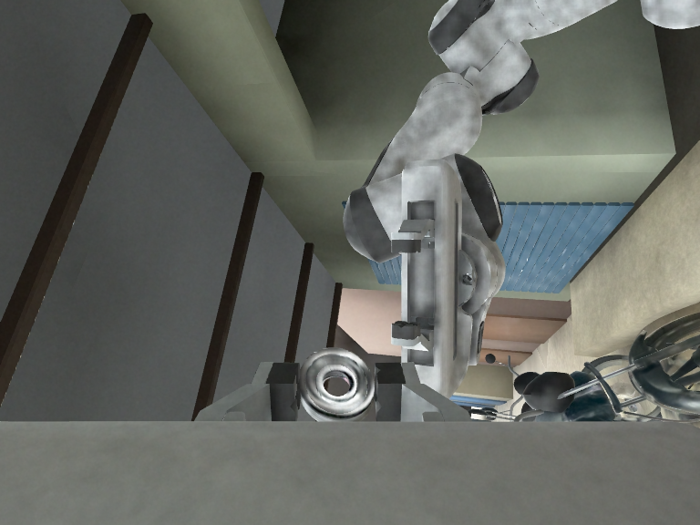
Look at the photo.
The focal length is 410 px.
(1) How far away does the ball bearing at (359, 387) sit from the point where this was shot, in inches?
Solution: 6 inches
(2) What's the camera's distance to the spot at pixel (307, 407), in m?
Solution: 0.16 meters
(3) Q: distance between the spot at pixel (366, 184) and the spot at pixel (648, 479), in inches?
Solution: 20 inches
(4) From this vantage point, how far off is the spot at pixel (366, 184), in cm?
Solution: 56 centimeters
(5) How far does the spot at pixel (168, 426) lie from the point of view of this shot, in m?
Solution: 0.10 meters
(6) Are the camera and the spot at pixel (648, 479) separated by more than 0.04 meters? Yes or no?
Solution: Yes
